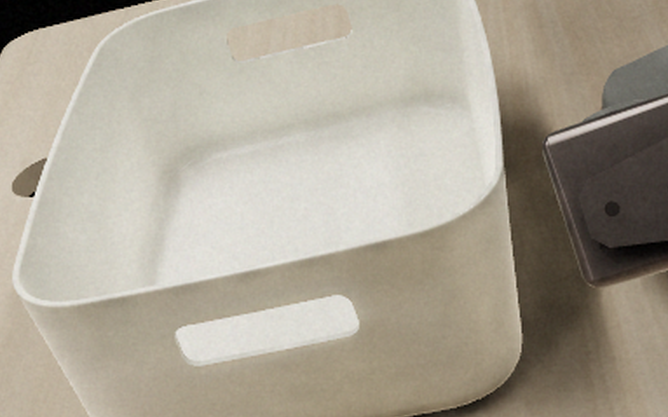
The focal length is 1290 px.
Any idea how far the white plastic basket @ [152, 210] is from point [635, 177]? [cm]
39.0 centimeters.
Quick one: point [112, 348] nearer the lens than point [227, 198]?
Yes.
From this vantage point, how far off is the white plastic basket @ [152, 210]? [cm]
70.0 centimeters.
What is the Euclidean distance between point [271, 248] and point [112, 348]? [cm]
17.1 centimeters.
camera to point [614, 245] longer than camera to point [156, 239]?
No.
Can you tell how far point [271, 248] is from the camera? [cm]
65.3 centimeters.
